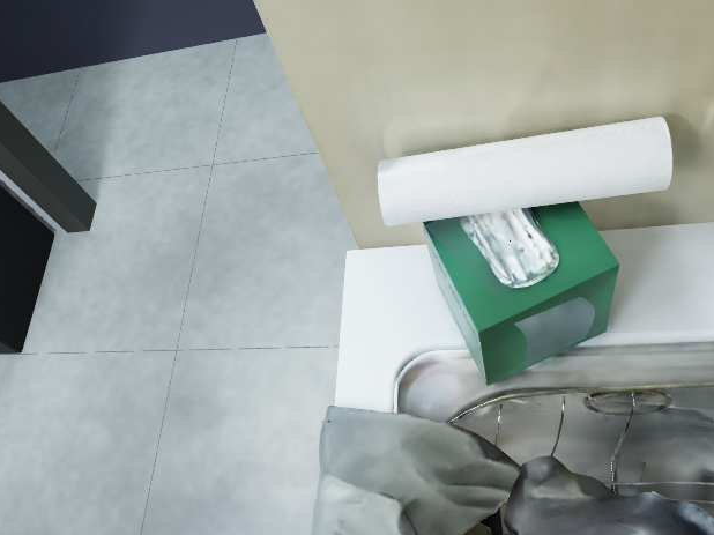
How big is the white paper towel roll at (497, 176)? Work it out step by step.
Actual size ≈ 21.4 cm
Endpoints: (379, 193), (672, 151)
Size in the image = √((672 − 379)² + (193 − 151)²) = 296 px
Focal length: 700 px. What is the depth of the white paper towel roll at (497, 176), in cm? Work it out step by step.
Distance = focal length × actual size ÷ size in the image = 700 × 21.4 ÷ 296 = 50.6 cm
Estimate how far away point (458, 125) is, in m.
0.573
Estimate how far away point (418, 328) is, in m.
0.696
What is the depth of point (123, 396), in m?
1.815
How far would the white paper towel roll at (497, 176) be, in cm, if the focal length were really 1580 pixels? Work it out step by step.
Distance = focal length × actual size ÷ size in the image = 1580 × 21.4 ÷ 296 = 114.2 cm
